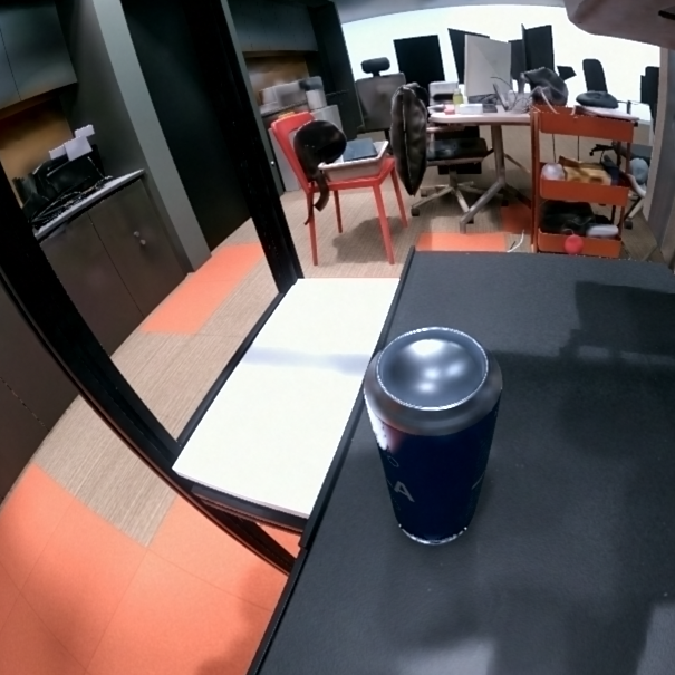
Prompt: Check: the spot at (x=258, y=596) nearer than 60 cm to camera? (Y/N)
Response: N

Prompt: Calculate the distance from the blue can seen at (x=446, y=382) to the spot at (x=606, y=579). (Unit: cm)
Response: 17.3

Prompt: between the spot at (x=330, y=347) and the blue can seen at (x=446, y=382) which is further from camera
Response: spot at (x=330, y=347)

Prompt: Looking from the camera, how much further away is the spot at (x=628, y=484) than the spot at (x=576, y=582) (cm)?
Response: 3.1

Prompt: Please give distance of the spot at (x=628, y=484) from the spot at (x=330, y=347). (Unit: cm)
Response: 29.2

